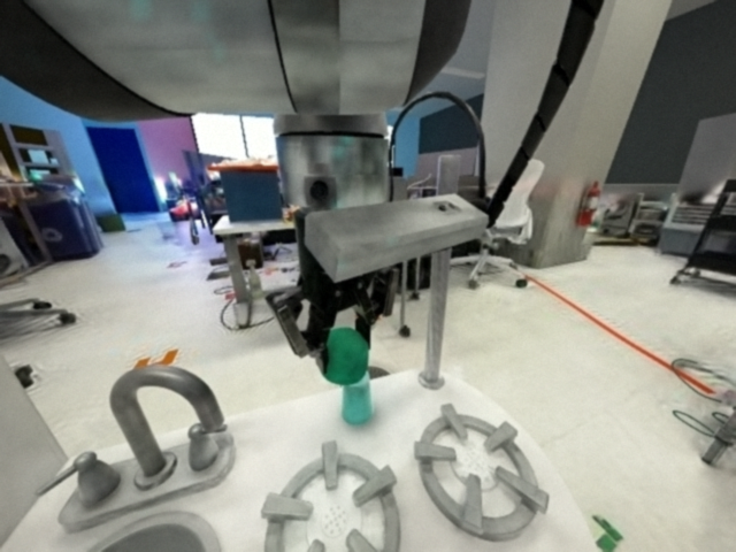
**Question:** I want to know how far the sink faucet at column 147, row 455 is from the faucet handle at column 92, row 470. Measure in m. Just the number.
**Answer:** 0.050

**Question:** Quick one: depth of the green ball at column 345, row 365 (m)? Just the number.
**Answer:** 0.260

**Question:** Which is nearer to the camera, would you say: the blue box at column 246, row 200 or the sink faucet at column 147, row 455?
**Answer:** sink faucet

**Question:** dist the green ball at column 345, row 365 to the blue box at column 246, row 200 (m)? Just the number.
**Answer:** 1.293

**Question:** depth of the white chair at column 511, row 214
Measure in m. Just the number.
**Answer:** 1.843

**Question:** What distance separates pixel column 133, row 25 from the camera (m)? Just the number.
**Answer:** 0.071

